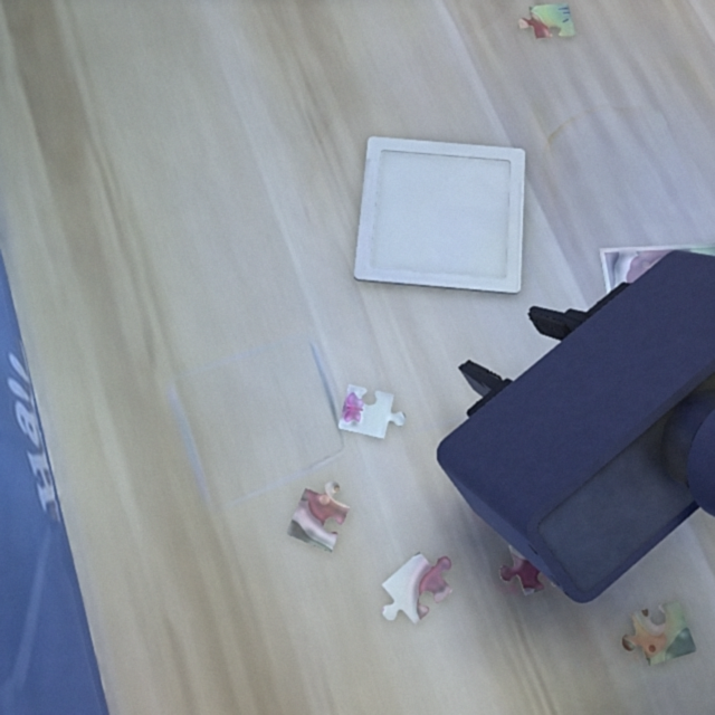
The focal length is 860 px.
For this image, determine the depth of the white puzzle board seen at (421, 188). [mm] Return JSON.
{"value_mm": 593}

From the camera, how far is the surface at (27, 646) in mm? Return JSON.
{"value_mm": 409}

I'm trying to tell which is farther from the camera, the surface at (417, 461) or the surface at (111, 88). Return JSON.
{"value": "surface at (111, 88)"}

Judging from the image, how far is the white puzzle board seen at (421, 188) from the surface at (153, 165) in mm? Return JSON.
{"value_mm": 187}

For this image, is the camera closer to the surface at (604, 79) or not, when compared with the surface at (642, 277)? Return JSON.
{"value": false}

